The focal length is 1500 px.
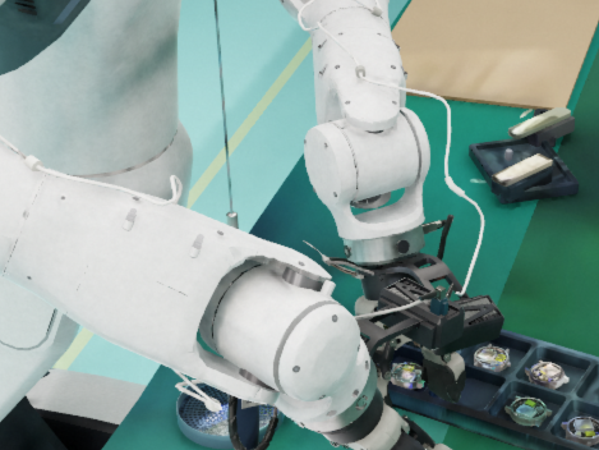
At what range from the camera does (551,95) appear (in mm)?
2113

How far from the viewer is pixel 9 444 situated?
1.96 m

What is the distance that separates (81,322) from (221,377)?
0.10 metres

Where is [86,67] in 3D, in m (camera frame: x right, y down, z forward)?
(-0.207, -0.153, 1.471)

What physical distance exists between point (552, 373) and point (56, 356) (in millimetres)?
553

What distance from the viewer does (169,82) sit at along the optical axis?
1.58 meters

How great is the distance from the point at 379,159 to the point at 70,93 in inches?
13.28

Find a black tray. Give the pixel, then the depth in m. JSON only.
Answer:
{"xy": [526, 147], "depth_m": 1.978}

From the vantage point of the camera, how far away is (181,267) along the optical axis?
1018 mm

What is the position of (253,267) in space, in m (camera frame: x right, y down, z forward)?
(-0.033, 0.031, 1.073)

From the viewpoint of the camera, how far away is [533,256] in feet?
5.80

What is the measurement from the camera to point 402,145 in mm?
1366

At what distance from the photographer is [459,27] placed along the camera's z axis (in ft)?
7.62

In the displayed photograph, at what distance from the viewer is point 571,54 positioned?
2.23 metres
